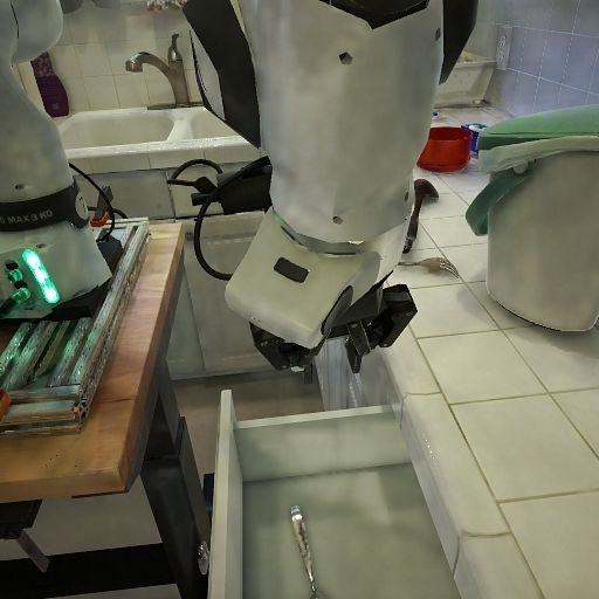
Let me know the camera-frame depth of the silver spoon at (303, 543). Its depth is about 56.8 cm.
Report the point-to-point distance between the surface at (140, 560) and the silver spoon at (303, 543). It comes to 70.3 cm.
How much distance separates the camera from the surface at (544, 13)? I'd estimate 125.7 cm.
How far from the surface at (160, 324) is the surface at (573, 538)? 56.5 cm
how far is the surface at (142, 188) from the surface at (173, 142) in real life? About 16.4 cm apart.
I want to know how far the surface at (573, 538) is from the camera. Somewhere near 37.2 cm.
